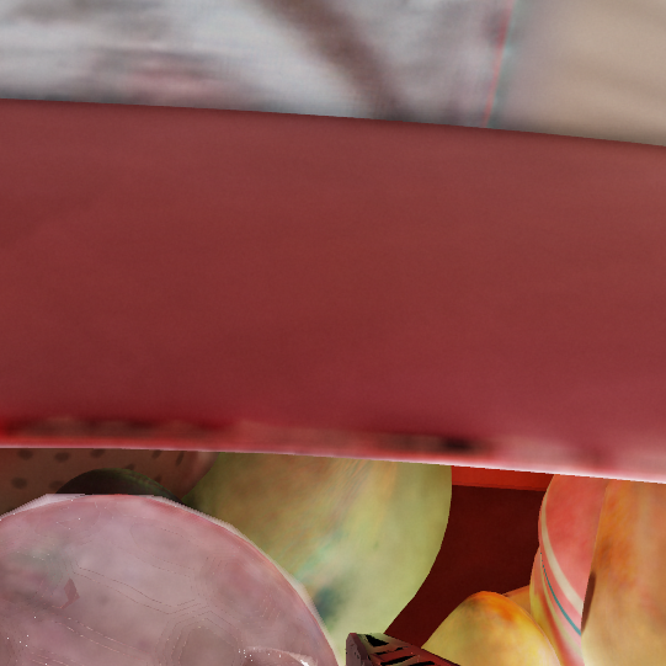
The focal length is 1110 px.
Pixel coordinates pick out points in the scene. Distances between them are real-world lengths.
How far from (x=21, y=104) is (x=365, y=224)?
0.295 ft

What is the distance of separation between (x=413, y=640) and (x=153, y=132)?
18.3cm

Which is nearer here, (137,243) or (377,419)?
(377,419)

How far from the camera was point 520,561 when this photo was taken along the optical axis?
1.069 feet

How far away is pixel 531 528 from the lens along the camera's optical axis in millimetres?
319

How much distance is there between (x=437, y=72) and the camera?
10.01 inches

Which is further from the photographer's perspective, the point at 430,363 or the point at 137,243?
the point at 137,243

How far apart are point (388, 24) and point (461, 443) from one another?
127 mm

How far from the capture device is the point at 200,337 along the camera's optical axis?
0.167 meters

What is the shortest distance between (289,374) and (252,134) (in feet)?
0.316

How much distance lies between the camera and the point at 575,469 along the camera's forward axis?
152mm

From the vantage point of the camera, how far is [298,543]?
0.726ft

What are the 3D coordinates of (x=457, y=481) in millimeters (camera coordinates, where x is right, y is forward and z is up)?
(30, 272, -36)

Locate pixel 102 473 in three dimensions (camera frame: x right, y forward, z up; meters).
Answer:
(-0.049, 0.232, -0.030)

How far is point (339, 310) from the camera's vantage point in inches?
7.05

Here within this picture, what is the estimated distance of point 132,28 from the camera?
0.245m

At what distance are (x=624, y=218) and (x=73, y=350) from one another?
11.6 cm

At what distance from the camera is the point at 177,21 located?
0.245 metres

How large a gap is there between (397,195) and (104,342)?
0.079m

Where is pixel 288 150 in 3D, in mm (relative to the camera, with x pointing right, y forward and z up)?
(-9, 236, 38)
